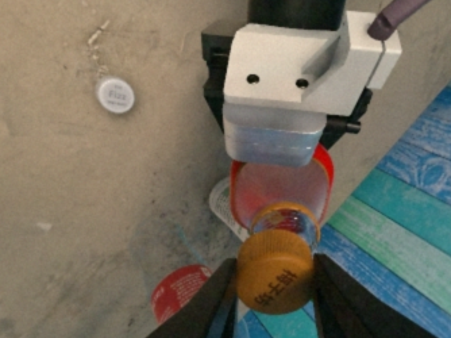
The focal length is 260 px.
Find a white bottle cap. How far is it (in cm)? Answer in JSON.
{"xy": [104, 91], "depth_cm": 22.8}
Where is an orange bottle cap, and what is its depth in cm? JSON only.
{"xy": [278, 258], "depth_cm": 8.5}
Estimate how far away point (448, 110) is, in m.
0.645
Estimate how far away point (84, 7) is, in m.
0.205
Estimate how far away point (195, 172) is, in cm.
34.0
